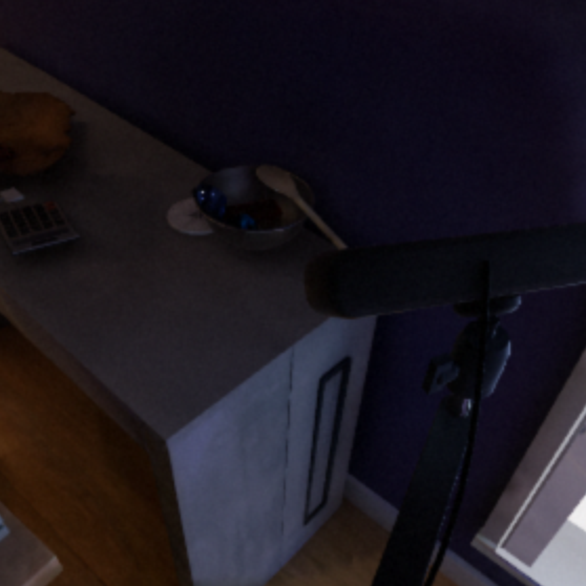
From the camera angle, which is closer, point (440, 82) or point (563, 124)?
point (563, 124)

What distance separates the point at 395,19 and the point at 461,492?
2.225 feet

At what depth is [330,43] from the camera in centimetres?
86.3

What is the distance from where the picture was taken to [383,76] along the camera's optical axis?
82.9 centimetres

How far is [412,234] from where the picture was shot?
3.045 feet

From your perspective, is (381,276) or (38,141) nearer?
(381,276)

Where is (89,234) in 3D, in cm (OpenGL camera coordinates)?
(-33.2, 9.4, -101.2)

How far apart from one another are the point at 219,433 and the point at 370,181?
44.7cm

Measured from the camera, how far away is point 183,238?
1.02 meters

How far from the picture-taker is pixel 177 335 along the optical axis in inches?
33.41

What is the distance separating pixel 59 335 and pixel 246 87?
506 mm

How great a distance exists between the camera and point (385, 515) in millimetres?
1391

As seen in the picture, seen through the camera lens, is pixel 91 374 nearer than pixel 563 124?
No

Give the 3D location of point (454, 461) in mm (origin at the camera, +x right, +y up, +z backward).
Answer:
(85, -88, -300)

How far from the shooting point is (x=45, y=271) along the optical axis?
93.6 centimetres

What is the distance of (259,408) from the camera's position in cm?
86.4

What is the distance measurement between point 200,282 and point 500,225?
454 millimetres
